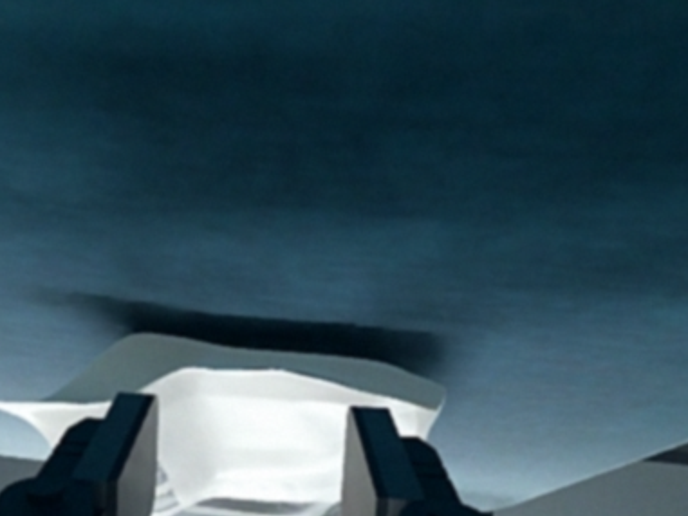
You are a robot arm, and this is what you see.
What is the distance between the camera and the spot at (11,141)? about 10.0 cm
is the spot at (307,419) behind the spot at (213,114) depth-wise yes
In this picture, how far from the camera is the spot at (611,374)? about 19.5 cm
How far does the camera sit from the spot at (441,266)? about 13.3 cm
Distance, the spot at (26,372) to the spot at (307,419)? about 14.2 cm
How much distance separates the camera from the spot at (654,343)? about 16.6 cm
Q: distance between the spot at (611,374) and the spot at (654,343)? about 3.0 cm
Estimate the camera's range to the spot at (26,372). about 28.5 cm
